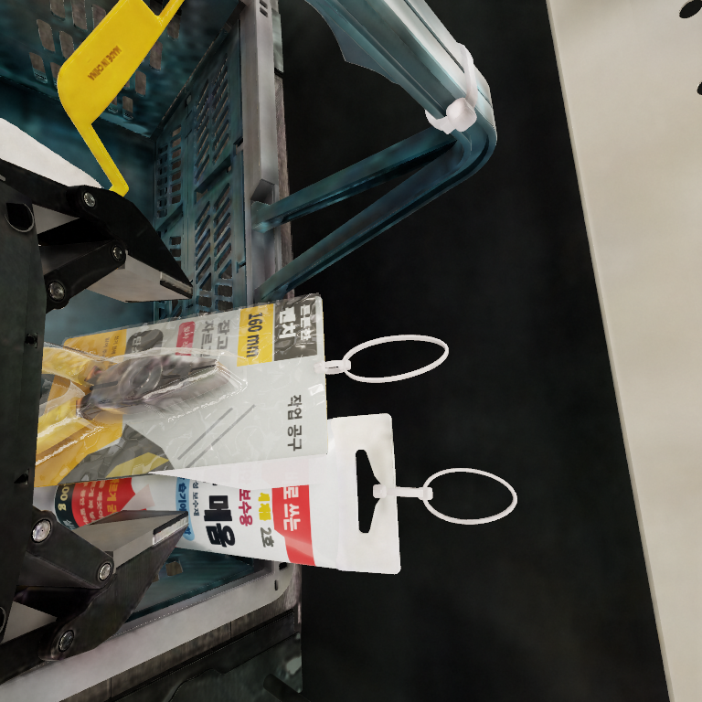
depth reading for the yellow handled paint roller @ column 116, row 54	188 millimeters
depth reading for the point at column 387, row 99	307 millimeters
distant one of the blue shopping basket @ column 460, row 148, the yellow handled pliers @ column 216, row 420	The yellow handled pliers
